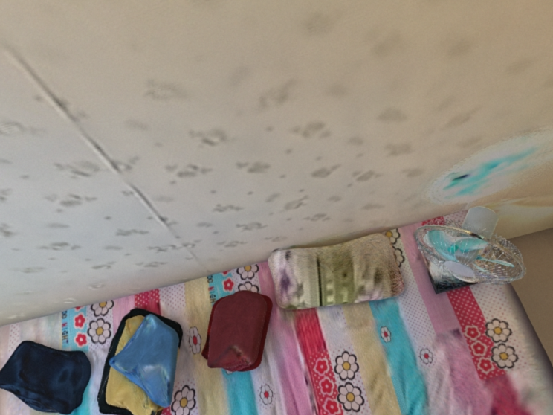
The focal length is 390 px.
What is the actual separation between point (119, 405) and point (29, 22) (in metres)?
1.187

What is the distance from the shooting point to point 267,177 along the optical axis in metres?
1.055

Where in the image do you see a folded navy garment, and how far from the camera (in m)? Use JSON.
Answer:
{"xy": [37, 375], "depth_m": 1.412}

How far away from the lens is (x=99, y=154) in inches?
33.39

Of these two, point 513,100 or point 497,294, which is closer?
point 513,100

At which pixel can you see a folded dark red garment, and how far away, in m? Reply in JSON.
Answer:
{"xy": [244, 322], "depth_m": 1.347}

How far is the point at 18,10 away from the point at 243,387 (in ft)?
4.084

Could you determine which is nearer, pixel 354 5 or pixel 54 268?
pixel 354 5

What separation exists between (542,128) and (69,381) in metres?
1.793

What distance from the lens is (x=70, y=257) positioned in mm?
1203

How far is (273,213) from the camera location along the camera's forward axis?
48.71 inches

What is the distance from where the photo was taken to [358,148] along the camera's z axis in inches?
40.45

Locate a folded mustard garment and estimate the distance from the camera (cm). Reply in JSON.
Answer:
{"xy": [121, 387], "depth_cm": 127.8}

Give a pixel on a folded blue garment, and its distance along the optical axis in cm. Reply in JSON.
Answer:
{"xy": [145, 350], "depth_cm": 128.5}

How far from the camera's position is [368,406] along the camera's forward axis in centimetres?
129.8

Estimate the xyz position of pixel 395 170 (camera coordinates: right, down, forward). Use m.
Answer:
(0.360, -0.109, 1.167)

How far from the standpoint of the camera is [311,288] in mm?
1433

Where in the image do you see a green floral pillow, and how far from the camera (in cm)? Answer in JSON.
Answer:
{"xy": [305, 275], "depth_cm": 144.4}

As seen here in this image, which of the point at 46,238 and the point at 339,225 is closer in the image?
the point at 46,238

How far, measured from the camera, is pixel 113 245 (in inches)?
46.91

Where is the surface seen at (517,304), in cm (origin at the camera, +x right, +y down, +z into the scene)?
(88.8, 35.7, 136.6)

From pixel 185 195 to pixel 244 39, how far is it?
0.482m
